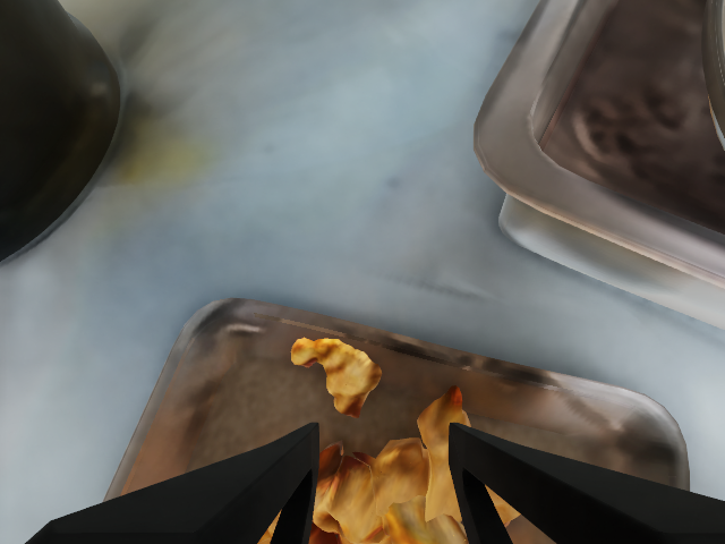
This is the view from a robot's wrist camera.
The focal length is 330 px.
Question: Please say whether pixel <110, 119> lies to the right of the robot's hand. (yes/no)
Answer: no

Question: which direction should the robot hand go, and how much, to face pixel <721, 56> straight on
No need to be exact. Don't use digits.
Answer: fifteen centimetres right / fifteen centimetres up

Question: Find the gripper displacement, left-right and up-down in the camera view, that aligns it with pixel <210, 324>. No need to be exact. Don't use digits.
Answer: nine centimetres left / two centimetres up

